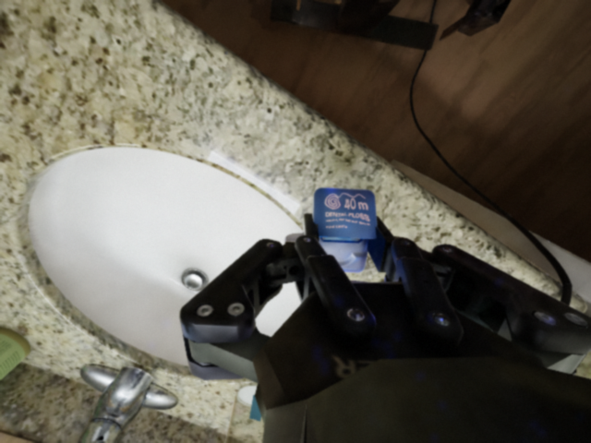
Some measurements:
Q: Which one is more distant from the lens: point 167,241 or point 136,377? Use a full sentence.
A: Between point 167,241 and point 136,377, the greater distance from the camera belongs to point 167,241.
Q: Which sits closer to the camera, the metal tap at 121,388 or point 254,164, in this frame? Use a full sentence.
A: Of the two, the metal tap at 121,388 and point 254,164, the one nearest the camera is point 254,164.
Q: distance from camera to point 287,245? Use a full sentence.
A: Point 287,245 has a depth from the camera of 5.1 inches.
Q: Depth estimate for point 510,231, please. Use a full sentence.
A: The photo places point 510,231 at a depth of 17.9 inches.
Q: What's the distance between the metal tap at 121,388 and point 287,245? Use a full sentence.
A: The Euclidean distance from the metal tap at 121,388 to point 287,245 measures 12.8 inches.
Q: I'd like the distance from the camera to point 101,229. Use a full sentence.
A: Seen from the camera, point 101,229 lies at a depth of 16.1 inches.
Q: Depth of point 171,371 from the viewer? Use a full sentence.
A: The distance from the camera to point 171,371 is 15.7 inches.
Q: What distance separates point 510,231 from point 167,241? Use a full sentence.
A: distance from point 510,231 to point 167,241 is roughly 25.2 inches
